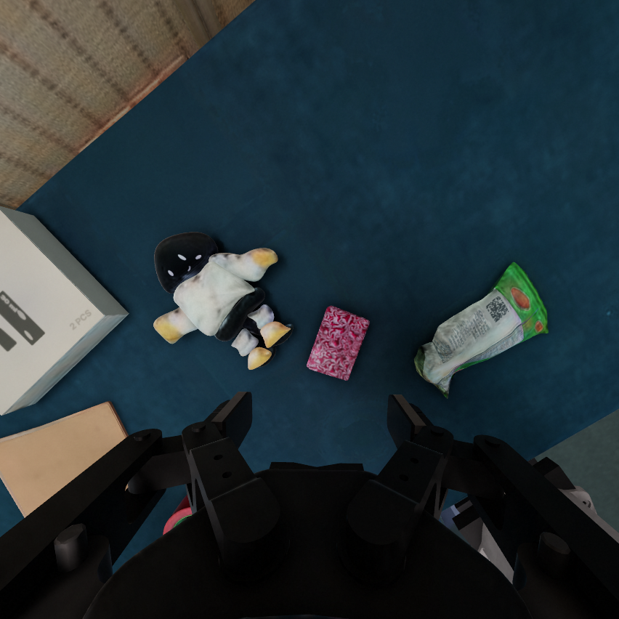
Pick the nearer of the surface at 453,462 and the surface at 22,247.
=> the surface at 453,462
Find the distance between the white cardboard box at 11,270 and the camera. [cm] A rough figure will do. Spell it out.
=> thirty-two centimetres
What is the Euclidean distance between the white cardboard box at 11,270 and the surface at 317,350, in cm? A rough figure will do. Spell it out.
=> thirty-eight centimetres
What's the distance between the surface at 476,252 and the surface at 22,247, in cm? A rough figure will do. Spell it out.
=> fifty-six centimetres
